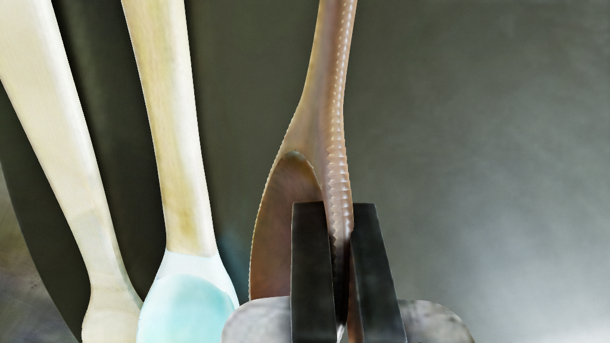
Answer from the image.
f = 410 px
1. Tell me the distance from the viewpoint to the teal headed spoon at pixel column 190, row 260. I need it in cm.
It's roughly 19.7 cm from the lens.
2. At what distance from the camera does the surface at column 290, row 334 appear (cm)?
The surface at column 290, row 334 sits about 6.7 cm away.
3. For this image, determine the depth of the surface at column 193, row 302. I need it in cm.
Somewhere near 23.1 cm.
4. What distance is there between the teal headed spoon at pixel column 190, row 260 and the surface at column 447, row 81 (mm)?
About 141 mm.
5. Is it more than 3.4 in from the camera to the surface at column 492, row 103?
yes
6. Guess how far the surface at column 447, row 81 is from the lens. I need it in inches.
I'd say 5.4 in.
